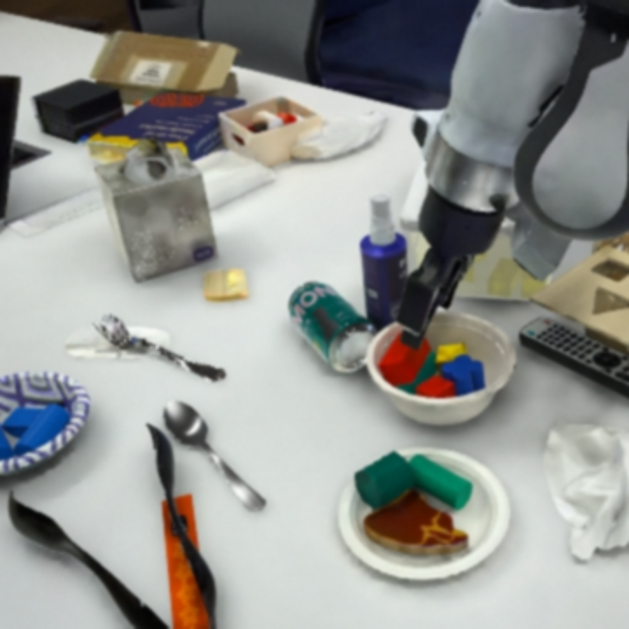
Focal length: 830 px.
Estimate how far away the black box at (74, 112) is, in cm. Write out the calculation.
Real size ≈ 16.4 cm
Endpoints: (38, 126), (120, 95)
Apparent size = √((120 − 38)² + (126 − 95)²) = 88 px
Distance = focal length × real size ÷ apparent size = 830 × 16.4 ÷ 88 = 154.7 cm
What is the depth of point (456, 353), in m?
0.89
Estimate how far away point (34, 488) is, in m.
0.81
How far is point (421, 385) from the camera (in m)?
0.85
